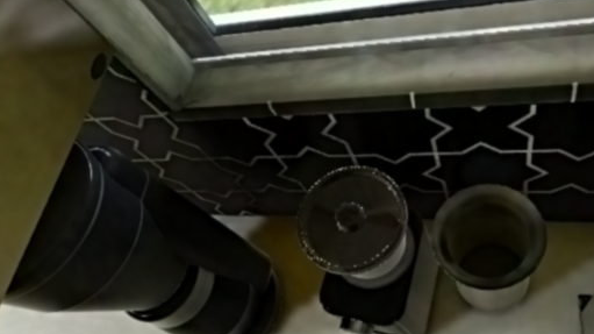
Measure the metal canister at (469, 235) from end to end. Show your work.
Physical size ≈ 12.9 cm
Edge pixels: (433, 218), (536, 268)
Size in pixels = √((536 - 433)² + (268 - 218)²) = 114 px
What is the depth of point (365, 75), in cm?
49.2
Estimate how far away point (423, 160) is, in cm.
58.0
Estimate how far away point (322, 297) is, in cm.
57.2
